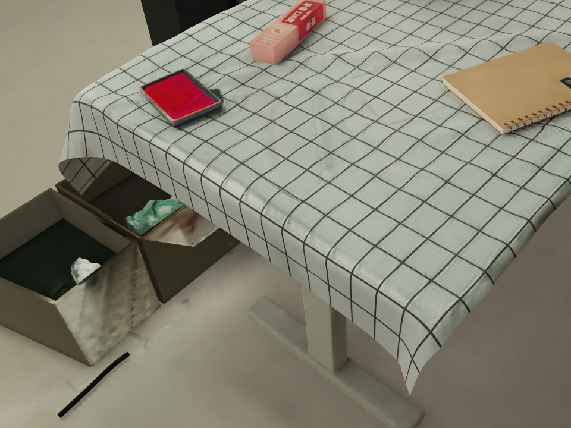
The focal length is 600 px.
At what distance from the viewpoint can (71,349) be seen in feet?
4.730

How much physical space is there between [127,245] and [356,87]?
0.722 m

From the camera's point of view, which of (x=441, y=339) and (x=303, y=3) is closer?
(x=441, y=339)

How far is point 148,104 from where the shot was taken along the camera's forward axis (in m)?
0.941

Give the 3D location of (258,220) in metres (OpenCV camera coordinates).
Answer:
(-0.035, 0.008, 0.775)

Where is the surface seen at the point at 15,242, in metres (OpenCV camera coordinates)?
(-0.691, 0.074, 1.558)

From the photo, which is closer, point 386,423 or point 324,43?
point 324,43

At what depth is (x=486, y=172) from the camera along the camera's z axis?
0.761 meters

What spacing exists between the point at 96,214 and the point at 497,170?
41.52 inches

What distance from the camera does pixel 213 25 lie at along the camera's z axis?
1.108 meters

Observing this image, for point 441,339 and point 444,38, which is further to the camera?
point 444,38

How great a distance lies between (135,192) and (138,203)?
50mm

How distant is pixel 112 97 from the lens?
958mm

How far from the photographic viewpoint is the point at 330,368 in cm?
135.8

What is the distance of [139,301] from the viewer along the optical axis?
1.504 m

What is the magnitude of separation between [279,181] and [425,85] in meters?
0.304

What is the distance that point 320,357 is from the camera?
53.67 inches
